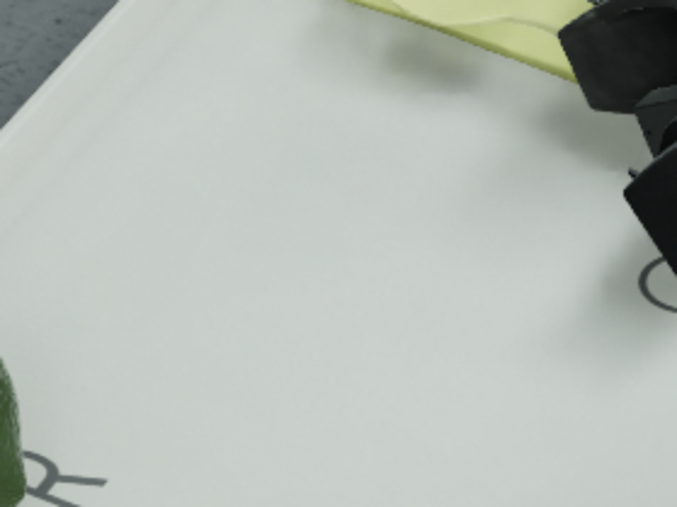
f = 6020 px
### Guess how far the spot at (37,151) is from the lens.
[1] 0.7 metres
[2] 2.2 metres
[3] 1.5 metres
[4] 1.0 metres
3

### camera to the spot at (340,15) distance pls
[1] 1.5 metres
[2] 0.9 metres
1

### Looking at this photo, what's the depth of the spot at (6,64)?
[1] 1.0 metres
[2] 1.5 metres
[3] 0.6 metres
[4] 0.4 metres
2

### Less than 1 metre from the camera: is that where the spot at (471,238) is?
[1] Yes
[2] No
2

### How far does the camera sit from the spot at (64,197)?
[1] 1.5 metres
[2] 2.8 metres
1

### How far is the spot at (617,258) from me, looking through this camera?
[1] 0.4 metres
[2] 0.6 metres
[3] 1.5 metres
[4] 1.0 metres
3

### What's the range from the camera to the spot at (539,35)?
[1] 1.0 metres
[2] 1.5 metres
2

